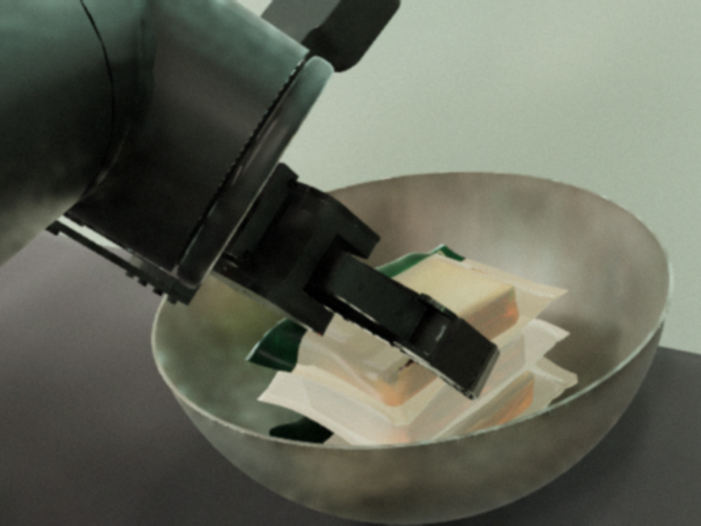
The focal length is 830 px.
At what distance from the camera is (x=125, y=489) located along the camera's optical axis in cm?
55.7

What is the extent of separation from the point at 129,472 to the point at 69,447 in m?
0.07

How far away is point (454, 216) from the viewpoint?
1.941 ft

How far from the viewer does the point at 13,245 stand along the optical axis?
0.16 m

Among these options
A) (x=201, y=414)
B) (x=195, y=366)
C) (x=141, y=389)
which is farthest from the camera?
(x=141, y=389)

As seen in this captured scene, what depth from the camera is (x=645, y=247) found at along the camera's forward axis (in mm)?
473

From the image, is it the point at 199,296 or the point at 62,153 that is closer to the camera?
the point at 62,153

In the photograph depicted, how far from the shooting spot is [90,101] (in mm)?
173

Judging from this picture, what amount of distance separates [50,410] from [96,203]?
19.09 inches

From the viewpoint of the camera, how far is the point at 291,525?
0.50 meters

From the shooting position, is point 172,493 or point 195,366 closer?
point 195,366

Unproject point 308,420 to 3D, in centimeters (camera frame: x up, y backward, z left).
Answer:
(-9.7, -51.6, 2.6)

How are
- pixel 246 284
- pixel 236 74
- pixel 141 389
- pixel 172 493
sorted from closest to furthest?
pixel 236 74 < pixel 246 284 < pixel 172 493 < pixel 141 389

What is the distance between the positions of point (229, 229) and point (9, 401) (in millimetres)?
535

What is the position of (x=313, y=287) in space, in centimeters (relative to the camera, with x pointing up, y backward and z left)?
(-1.2, -39.8, 1.8)

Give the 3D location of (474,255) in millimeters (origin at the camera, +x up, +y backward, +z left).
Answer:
(5, -589, -88)

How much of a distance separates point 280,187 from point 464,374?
4.88 inches

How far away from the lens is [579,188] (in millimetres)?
526

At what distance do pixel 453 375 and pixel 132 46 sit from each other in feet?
0.78

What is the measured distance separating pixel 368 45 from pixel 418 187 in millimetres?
228

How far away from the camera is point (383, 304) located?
0.37m

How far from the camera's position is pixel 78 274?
34.02 inches

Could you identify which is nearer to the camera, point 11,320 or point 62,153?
point 62,153
